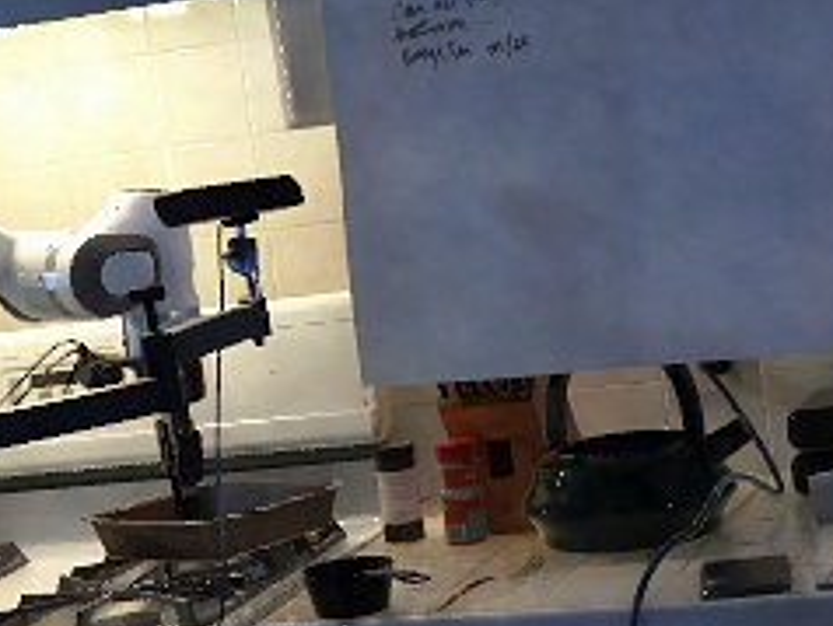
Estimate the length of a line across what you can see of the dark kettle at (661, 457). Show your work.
Physical span ≈ 19.9 cm
Edge pixels: (535, 467), (734, 452)
Span in pixels = √((734 − 535)² + (467 − 452)²) = 200 px
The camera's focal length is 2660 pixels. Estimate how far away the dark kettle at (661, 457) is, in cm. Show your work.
Distance from the camera = focal length × physical span / span in pixels = 2660 × 19.9 / 200 = 264.7 cm
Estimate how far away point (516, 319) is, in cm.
267.4
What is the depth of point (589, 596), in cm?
249.4
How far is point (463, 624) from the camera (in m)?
2.47
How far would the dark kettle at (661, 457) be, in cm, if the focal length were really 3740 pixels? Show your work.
Distance from the camera = focal length × physical span / span in pixels = 3740 × 19.9 / 200 = 372.1 cm
